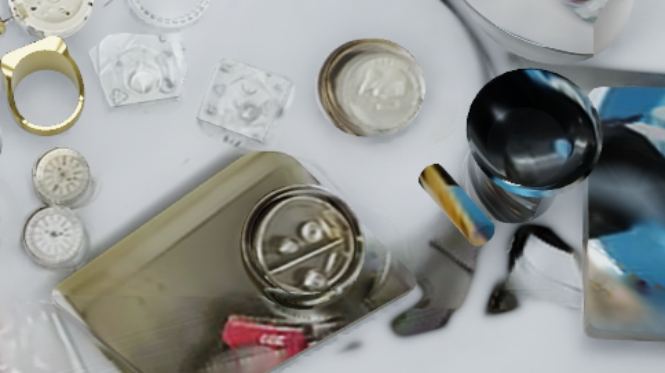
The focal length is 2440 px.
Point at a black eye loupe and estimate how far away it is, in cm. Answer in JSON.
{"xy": [515, 156], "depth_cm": 67.7}
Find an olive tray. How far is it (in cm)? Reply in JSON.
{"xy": [190, 299], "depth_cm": 68.2}
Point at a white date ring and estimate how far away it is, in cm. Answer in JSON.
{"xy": [139, 7], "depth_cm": 71.9}
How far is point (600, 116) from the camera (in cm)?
70.4
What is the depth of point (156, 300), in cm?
68.2
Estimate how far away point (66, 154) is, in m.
0.70
